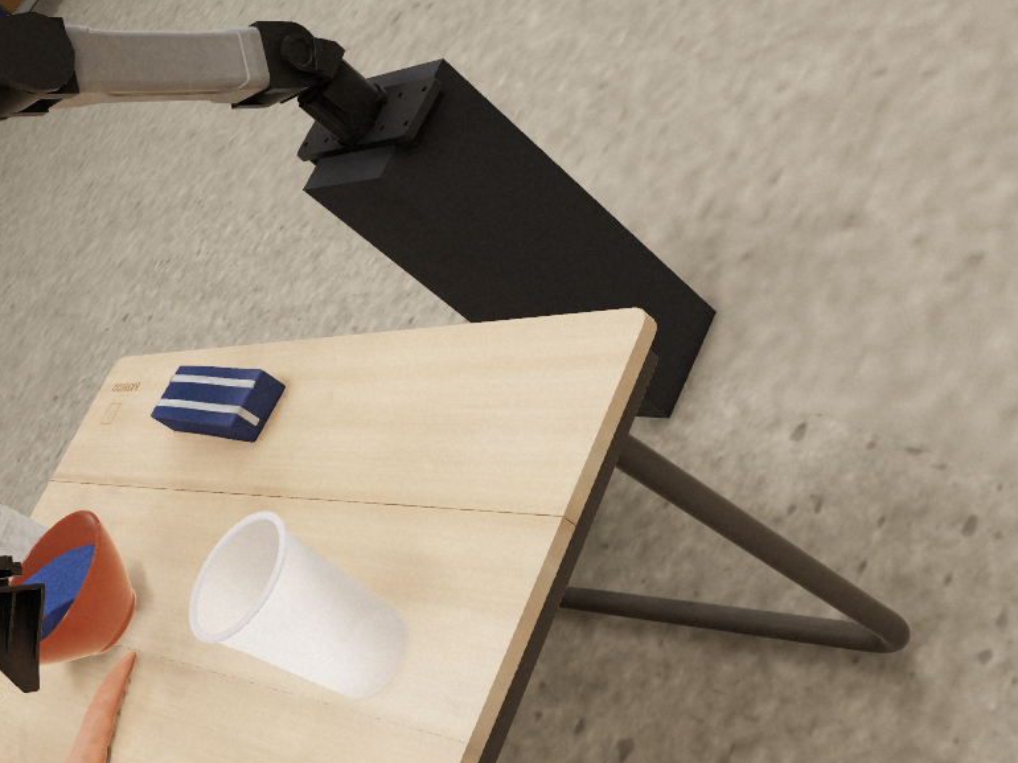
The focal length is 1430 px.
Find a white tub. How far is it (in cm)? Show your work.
Location: (298, 618)
Edge pixels: (208, 554), (380, 690)
Span in the image = √((380 − 208)² + (690 − 554)²) = 219 px
True span ≈ 14.1 cm
Distance = focal length × true span ÷ span in the image = 1430 × 14.1 ÷ 219 = 92.1 cm
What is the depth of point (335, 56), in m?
1.328
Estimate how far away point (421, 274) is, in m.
1.509
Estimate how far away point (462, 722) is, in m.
0.853
